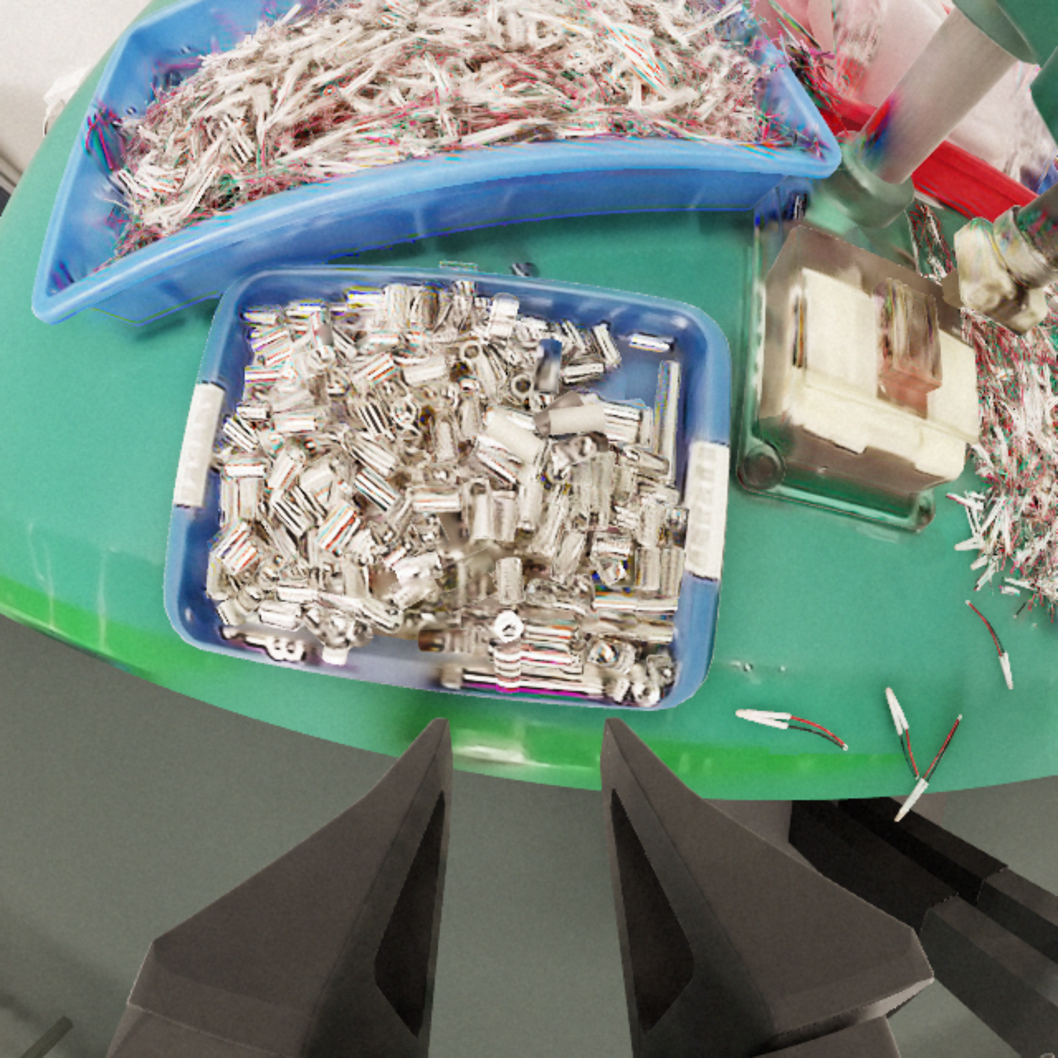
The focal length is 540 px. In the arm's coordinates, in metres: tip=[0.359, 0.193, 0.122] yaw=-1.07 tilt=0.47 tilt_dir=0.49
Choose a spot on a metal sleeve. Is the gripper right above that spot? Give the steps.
Metal sleeve: pixel (551, 347)
Going straight down, the gripper lands at: (522, 665)
Error right in the image: about 0.011 m
Error up in the image: about 0.115 m
Image right, in the arm's axes = (cos(yaw), sin(yaw)) = (cos(-1.07), sin(-1.07)) = (0.480, -0.877)
Image up, in the arm's axes = (-sin(yaw), cos(yaw)) = (0.877, 0.480)
Move = error right * image right + error up * image up = 0.011 * (0.480, -0.877) + 0.115 * (0.877, 0.480) = (0.106, 0.046) m
Target = tip + move = (0.359, 0.193) + (0.106, 0.046) = (0.465, 0.239) m
Length of the move = sqrt(0.106^2 + 0.046^2) = 0.116 m
Lined up (within 0.02 m)? 0.116 >= 0.02, so no
